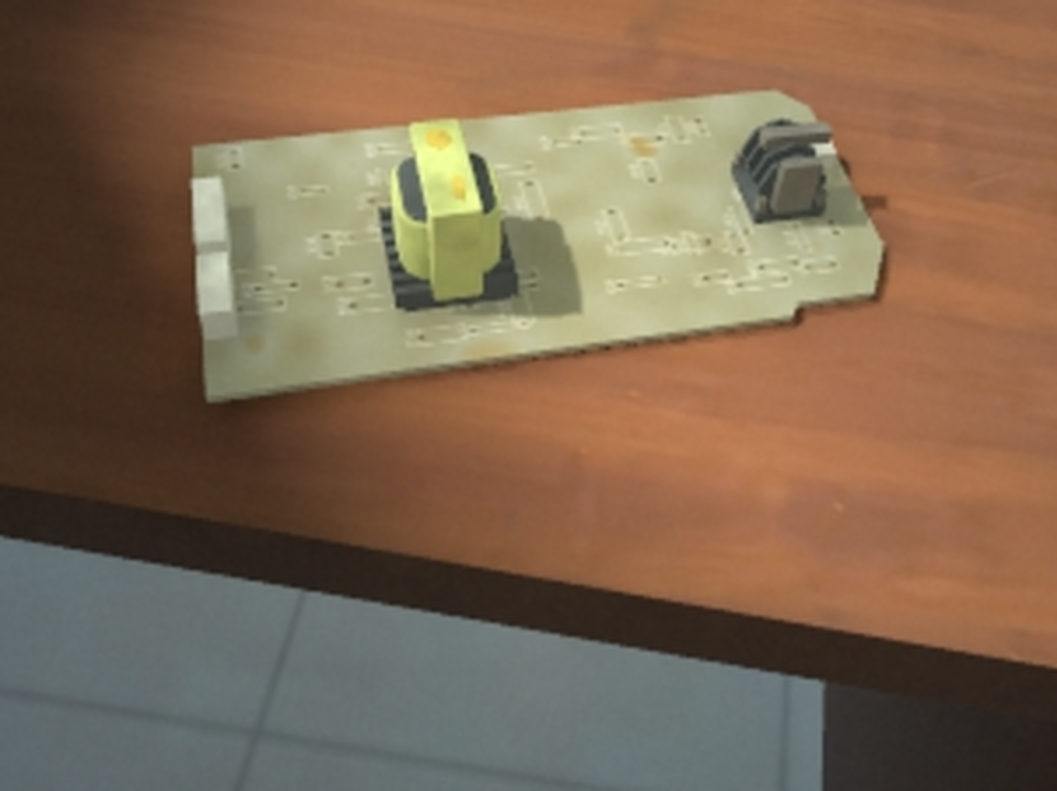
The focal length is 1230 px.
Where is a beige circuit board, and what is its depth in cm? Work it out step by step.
Location: (334, 264)
Edge pixels: (196, 274), (860, 204)
Size in the image = √((860 − 196)² + (274 − 204)²) = 668 px
True size ≈ 13.2 cm
Distance from the camera = focal length × true size ÷ size in the image = 1230 × 13.2 ÷ 668 = 24.3 cm
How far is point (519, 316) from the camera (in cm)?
22.9
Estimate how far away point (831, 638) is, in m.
0.20
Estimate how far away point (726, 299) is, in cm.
23.6
